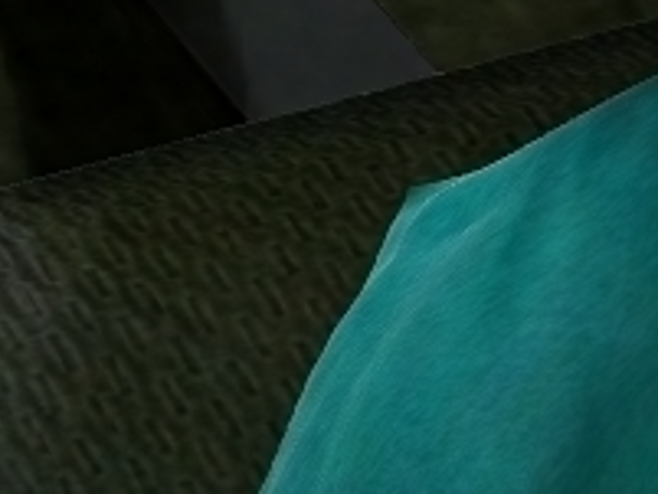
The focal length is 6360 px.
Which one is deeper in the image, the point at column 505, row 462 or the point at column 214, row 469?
point at column 214, row 469
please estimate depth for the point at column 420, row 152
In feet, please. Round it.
6
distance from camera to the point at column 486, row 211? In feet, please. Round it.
5
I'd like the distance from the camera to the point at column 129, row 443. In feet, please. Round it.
5
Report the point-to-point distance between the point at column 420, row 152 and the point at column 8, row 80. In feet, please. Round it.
2
